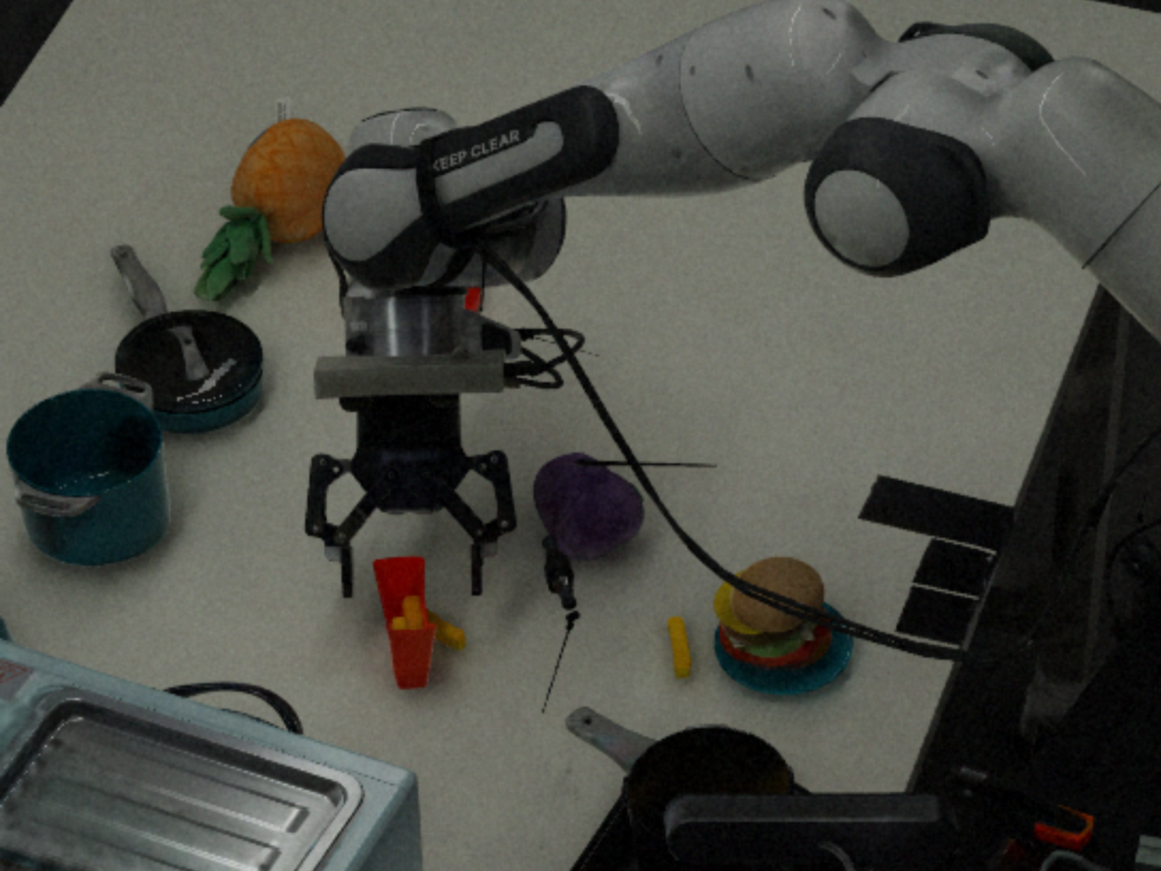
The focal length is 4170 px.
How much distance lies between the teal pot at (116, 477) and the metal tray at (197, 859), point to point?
0.60 metres

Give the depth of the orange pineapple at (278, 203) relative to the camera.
3.27 metres

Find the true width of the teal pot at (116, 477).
0.11 metres

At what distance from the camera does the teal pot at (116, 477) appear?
3.14 metres

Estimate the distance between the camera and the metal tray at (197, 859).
2.62 metres

